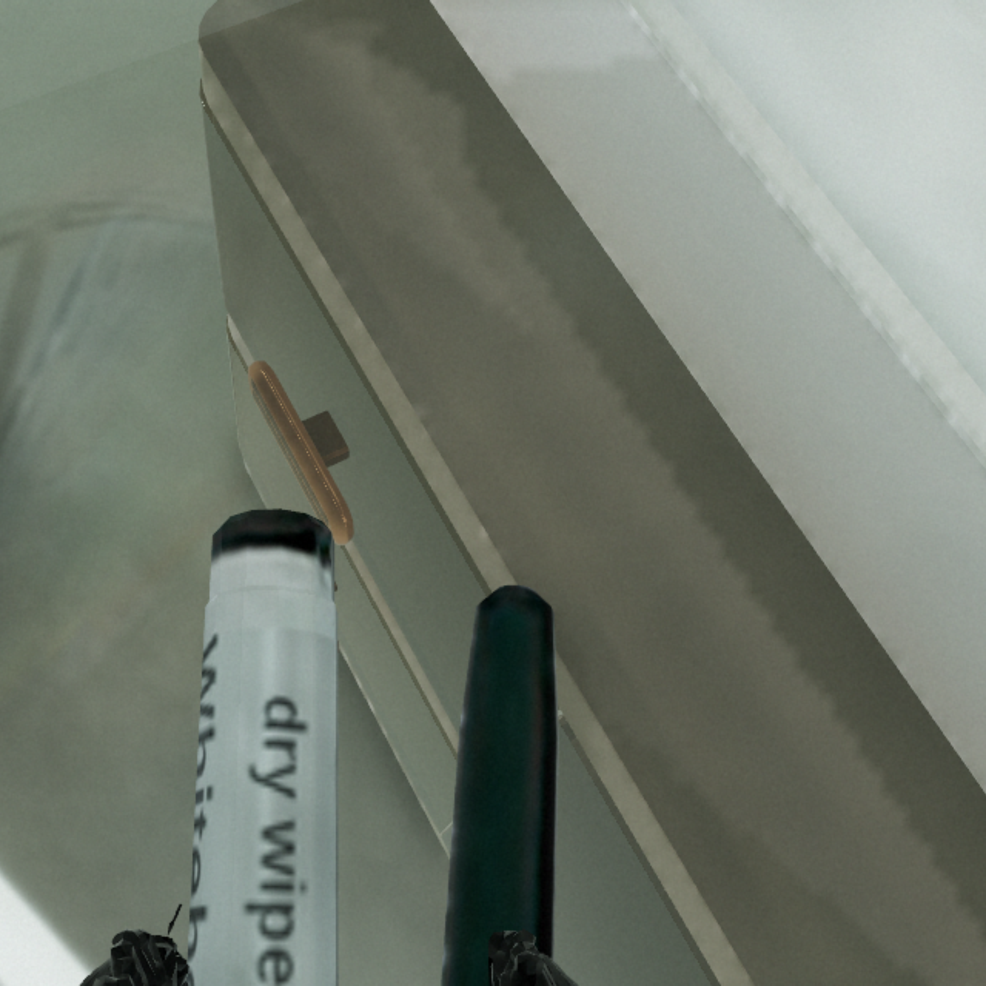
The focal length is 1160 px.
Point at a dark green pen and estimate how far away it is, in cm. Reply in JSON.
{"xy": [510, 817], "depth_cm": 11.1}
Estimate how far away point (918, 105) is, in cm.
8.4
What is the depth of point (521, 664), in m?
0.118
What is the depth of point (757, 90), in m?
0.084
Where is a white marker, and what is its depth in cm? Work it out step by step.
Location: (282, 567)
Edges: (198, 747), (338, 747)
Apparent size = 338 - 198 = 140 px
Physical size: about 1.4 cm
Distance from the camera = focal length * physical size / apparent size = 1160 * 1.4 / 140 = 11.6 cm
